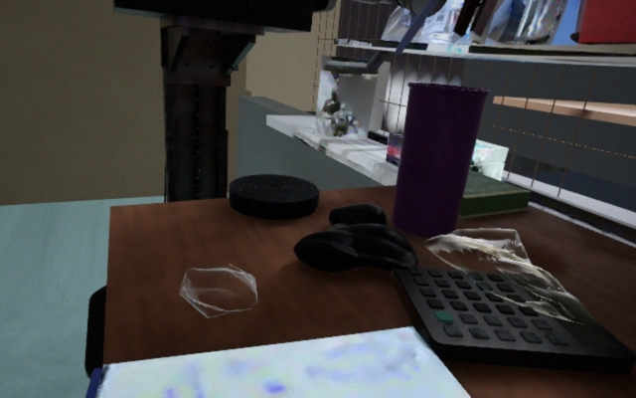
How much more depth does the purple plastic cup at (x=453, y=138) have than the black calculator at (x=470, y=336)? Just about 15.4 cm.
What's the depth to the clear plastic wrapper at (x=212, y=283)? I'd say 31.9 cm.
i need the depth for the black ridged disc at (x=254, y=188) Somewhere near 52.3 cm.
